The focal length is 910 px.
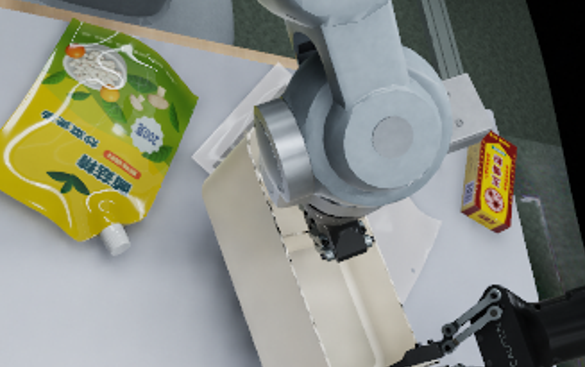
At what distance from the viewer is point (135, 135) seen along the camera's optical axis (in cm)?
82.7

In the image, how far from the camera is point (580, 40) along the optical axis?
2356 millimetres

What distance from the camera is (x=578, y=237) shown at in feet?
7.293

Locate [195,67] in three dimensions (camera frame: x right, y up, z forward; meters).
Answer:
(-0.100, 0.120, 0.931)

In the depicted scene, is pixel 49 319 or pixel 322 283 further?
pixel 322 283

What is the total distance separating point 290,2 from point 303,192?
107 millimetres

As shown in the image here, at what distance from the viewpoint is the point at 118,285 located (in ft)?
2.563

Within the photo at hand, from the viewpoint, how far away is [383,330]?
2.740 ft

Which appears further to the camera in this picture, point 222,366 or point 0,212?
point 222,366

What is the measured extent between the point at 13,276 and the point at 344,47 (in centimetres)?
40.0

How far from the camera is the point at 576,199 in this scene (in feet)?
7.415

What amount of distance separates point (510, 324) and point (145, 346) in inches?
11.92

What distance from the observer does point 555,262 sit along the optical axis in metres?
2.135

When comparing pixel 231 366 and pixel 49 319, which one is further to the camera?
pixel 231 366

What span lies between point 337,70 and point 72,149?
15.71 inches

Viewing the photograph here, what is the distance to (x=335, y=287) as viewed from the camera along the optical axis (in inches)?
33.26

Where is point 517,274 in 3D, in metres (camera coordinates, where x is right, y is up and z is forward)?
(0.265, -0.108, 1.084)
